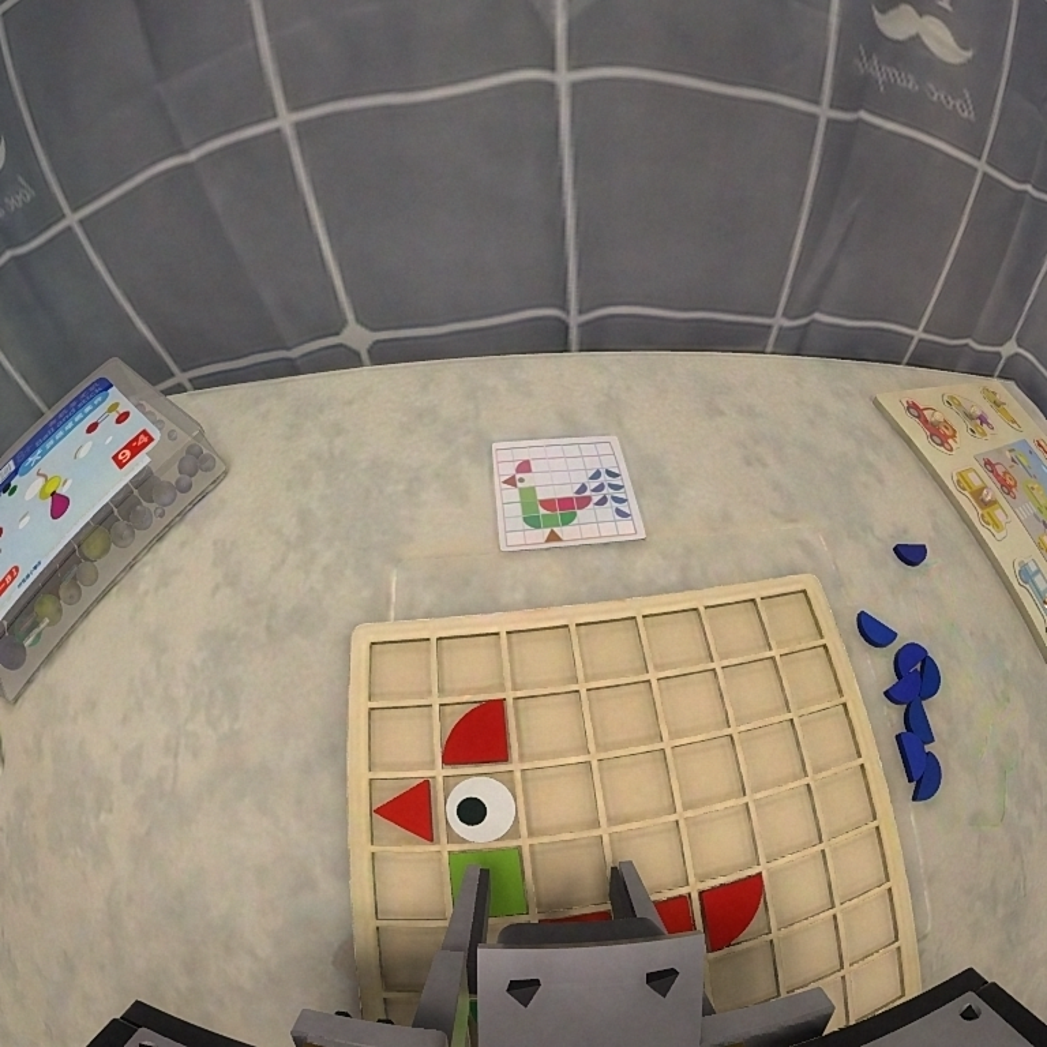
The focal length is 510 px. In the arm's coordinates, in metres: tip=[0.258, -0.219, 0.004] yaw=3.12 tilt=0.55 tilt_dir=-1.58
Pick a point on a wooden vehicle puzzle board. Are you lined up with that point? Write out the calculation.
Wooden vehicle puzzle board: pixel (1002, 450)
Spot straight below the gripper: (546, 877)
Gap right in the image ~ 0.373 m
Gap up in the image ~ 0.226 m
Image right, in the arm's axes = (cos(yaw), sin(yaw)) = (cos(3.12), sin(3.12)) = (-1.000, 0.022)
Image up, in the arm's axes = (-sin(yaw), cos(yaw)) = (-0.022, -1.000)
Move = gap right * image right + gap up * image up = 0.373 * (-1.000, 0.022) + 0.226 * (-0.022, -1.000) = (-0.378, -0.218) m
Goal = tip + move = (0.258, -0.219) + (-0.378, -0.218) = (-0.120, -0.437) m
Length of the move = sqrt((-0.378)**2 + (-0.218)**2) = 0.436 m
Lined up (within 0.02 m)? 0.436 >= 0.02, so no
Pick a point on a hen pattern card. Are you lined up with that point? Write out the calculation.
Hen pattern card: pixel (548, 509)
Spot straight below the gripper: (546, 877)
Gap right in the image ~ 0.003 m
Gap up in the image ~ 0.167 m
Image right, in the arm's axes = (cos(yaw), sin(yaw)) = (cos(3.12), sin(3.12)) = (-1.000, 0.022)
Image up, in the arm's axes = (-sin(yaw), cos(yaw)) = (-0.022, -1.000)
Move = gap right * image right + gap up * image up = 0.003 * (-1.000, 0.022) + 0.167 * (-0.022, -1.000) = (-0.007, -0.167) m
Goal = tip + move = (0.258, -0.219) + (-0.007, -0.167) = (0.251, -0.386) m
Length of the move = sqrt((-0.007)**2 + (-0.167)**2) = 0.167 m
Lined up (within 0.02 m)? 0.167 >= 0.02, so no
